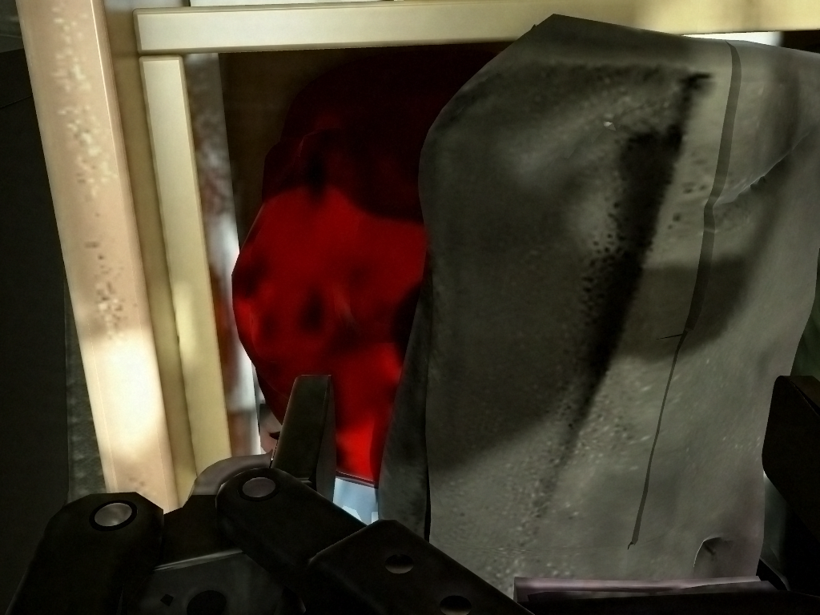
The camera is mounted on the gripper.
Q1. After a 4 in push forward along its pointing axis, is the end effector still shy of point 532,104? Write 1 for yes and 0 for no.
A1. 0

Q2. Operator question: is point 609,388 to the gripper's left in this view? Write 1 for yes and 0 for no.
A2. 0

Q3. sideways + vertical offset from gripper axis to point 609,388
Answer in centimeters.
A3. right by 3.1 and down by 3.0

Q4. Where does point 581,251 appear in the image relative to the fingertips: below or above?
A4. above

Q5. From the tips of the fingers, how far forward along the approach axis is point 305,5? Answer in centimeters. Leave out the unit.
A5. 7.9

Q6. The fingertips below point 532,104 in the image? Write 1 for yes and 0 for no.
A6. 1

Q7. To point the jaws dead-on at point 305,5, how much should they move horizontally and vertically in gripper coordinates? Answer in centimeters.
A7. left by 5.5 and up by 7.5

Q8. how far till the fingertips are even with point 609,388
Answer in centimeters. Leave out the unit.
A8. 5.7

